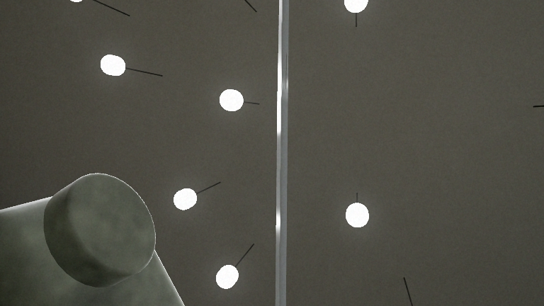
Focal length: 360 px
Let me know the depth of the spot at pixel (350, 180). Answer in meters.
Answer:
1.873 m.
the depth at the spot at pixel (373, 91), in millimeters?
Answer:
1804 mm.
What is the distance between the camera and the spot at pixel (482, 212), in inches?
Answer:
68.6 in.
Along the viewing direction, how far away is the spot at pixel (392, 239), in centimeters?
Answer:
185.3 cm.
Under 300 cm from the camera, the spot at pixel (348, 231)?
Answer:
Yes.
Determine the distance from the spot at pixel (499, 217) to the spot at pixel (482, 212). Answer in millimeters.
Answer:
78 mm.
